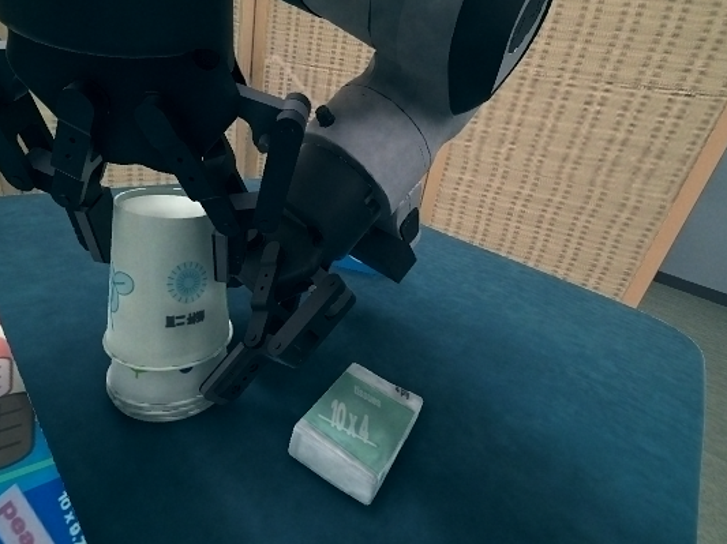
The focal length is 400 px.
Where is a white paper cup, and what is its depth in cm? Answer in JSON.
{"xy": [153, 227], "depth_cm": 19.3}
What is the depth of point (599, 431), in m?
0.291
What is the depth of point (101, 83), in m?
0.147
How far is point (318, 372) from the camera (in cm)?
29.8
